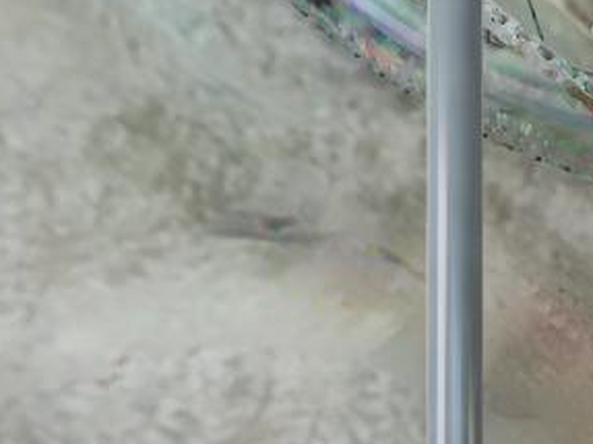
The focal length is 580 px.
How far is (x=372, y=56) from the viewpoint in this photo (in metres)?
0.405

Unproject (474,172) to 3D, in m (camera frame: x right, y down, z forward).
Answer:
(0.019, -0.005, 0.058)

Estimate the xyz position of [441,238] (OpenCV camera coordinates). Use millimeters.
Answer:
(15, 2, 58)

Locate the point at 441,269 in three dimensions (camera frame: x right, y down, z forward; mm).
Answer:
(15, 5, 57)

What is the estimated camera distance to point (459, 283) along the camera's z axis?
0.056 m

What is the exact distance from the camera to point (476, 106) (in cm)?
5.9

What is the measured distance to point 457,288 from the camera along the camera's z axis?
5.6 cm

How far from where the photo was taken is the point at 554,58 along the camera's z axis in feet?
0.752

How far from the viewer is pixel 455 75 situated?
6.0cm

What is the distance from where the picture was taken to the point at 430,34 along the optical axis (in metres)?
0.062

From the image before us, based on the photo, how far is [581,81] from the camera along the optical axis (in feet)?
0.739

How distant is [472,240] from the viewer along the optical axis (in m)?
0.057
